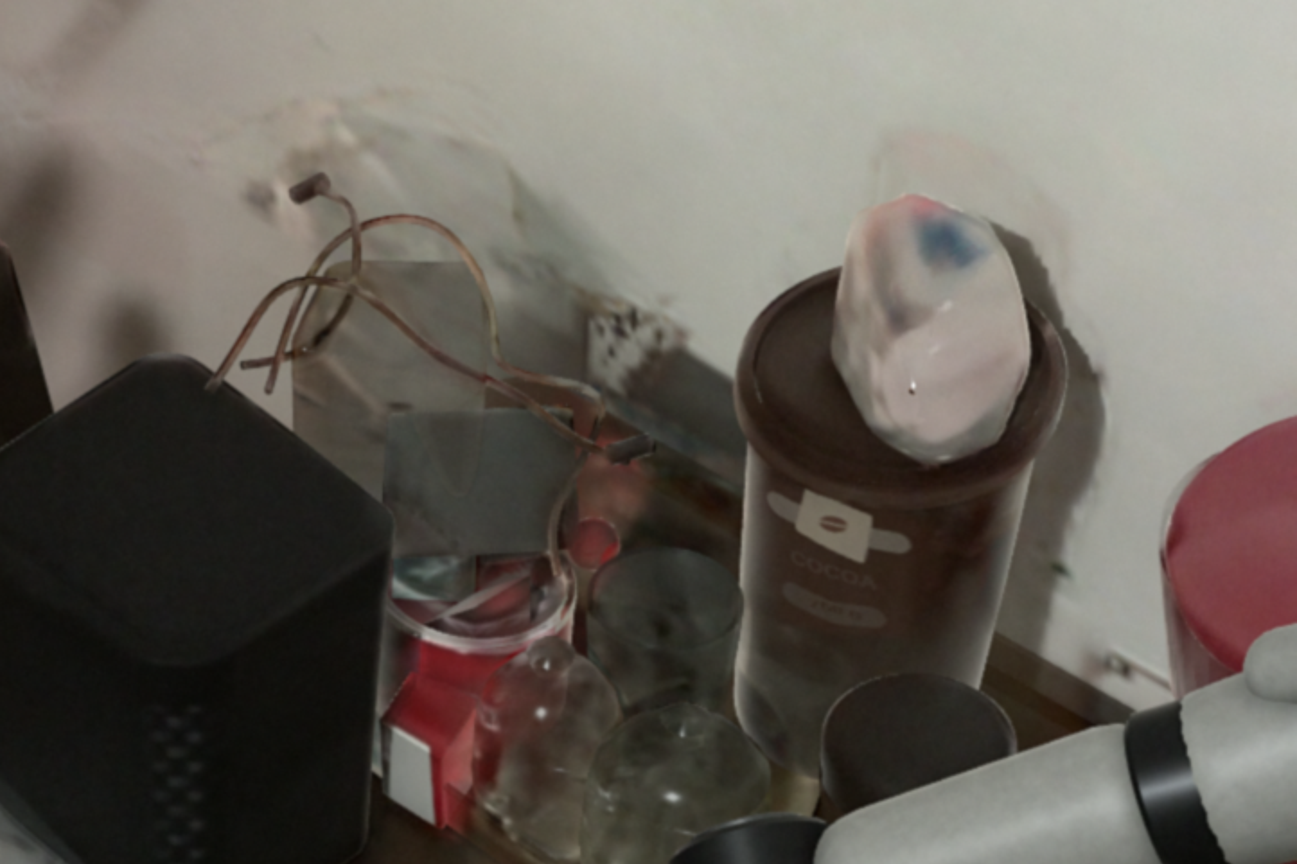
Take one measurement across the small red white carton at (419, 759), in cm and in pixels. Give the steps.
Real span ~ 6.4 cm
Endpoints: (394, 801), (462, 693)
Span in the image = sqrt((462 - 394)**2 + (801 - 693)**2) = 128 px
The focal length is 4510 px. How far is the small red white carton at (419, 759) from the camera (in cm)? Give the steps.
Depth = focal length * real span / span in the image = 4510 * 6.4 / 128 = 225.5 cm
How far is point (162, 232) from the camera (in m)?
2.655
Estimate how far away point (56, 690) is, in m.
2.067
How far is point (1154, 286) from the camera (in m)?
2.118
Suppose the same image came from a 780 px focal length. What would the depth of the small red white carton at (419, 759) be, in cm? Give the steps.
Depth = focal length * real span / span in the image = 780 * 6.4 / 128 = 39.0 cm
